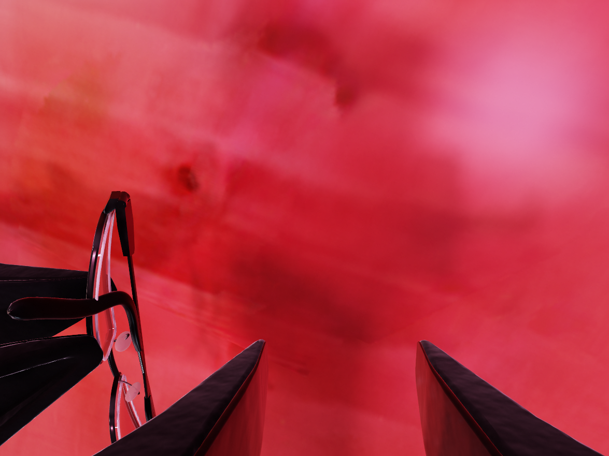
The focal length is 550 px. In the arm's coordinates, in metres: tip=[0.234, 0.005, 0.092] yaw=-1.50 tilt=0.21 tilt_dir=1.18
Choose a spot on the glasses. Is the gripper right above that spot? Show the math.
Glasses: pixel (96, 291)
Spot straight below the gripper: (399, 202)
Gap right in the image ~ -0.073 m
Gap up in the image ~ 0.004 m
Image right, in the arm's axes = (cos(yaw), sin(yaw)) = (cos(-1.50), sin(-1.50)) = (0.071, -0.997)
Image up, in the arm's axes = (-sin(yaw), cos(yaw)) = (0.997, 0.071)
Move = gap right * image right + gap up * image up = -0.073 * (0.071, -0.997) + 0.004 * (0.997, 0.071) = (-0.001, 0.073) m
Goal = tip + move = (0.234, 0.005) + (-0.001, 0.073) = (0.233, 0.078) m
Length of the move = sqrt((-0.001)**2 + 0.073**2) = 0.073 m
Lined up (within 0.02 m)? 0.073 >= 0.02, so no
